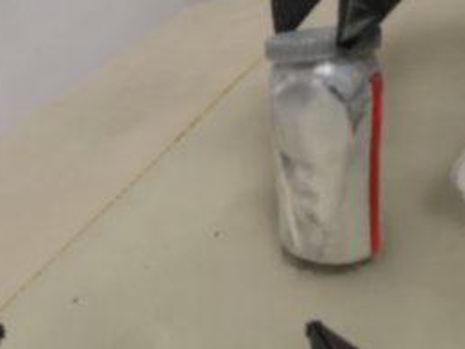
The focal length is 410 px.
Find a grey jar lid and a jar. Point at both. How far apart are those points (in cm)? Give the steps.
Grey jar lid: at (317, 38), depth ≈ 17.0 cm
Jar: at (313, 169), depth ≈ 19.0 cm
Gap across the image ≈ 5.5 cm
Depth gap = 19.0 - 17.0 = 2.0 cm
Total distance = √(gap across the image² + depth gap²) = √(5.5² + 2.0²) = 5.9 cm
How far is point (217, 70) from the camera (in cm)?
53.6
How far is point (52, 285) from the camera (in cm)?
30.3
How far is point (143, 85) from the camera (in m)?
0.609
